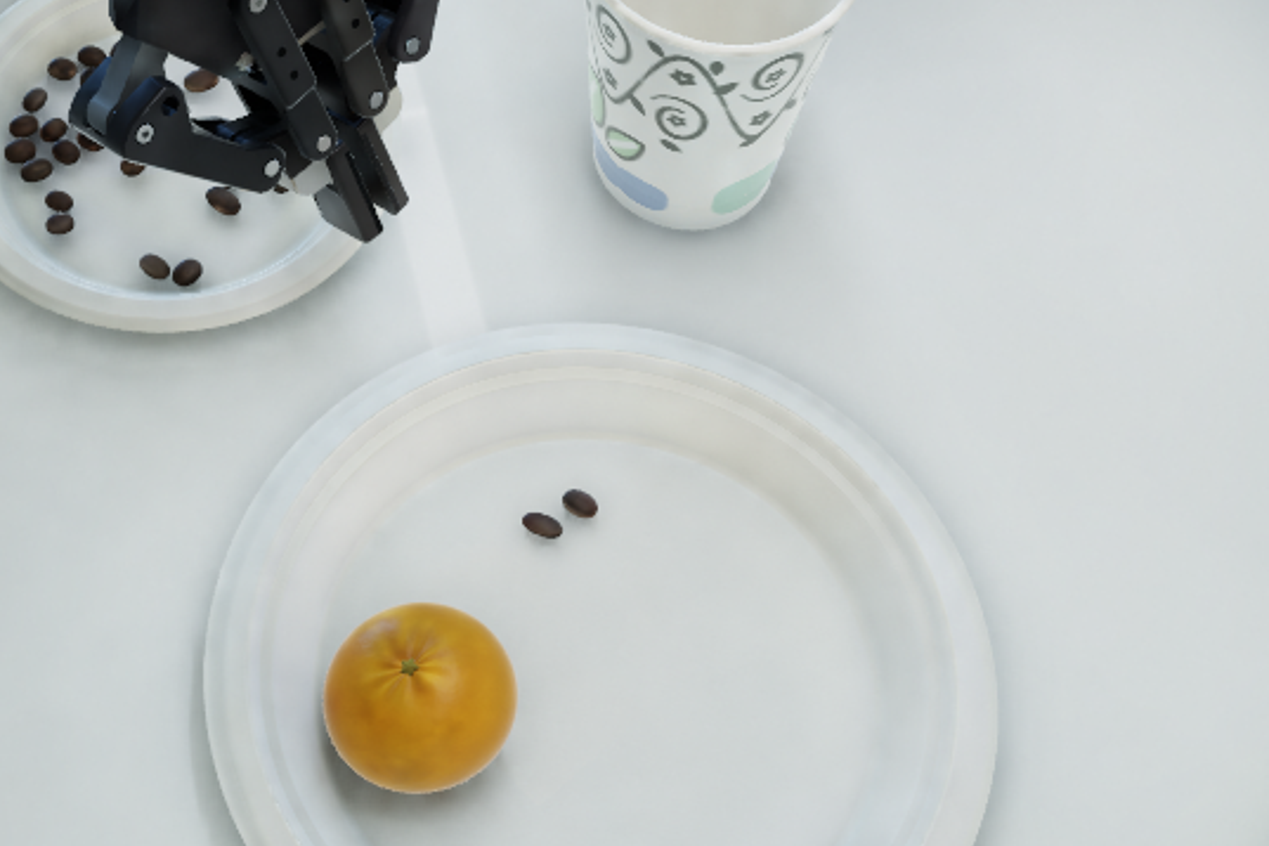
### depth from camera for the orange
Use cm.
69.2 cm

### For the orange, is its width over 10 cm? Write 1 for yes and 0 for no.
0

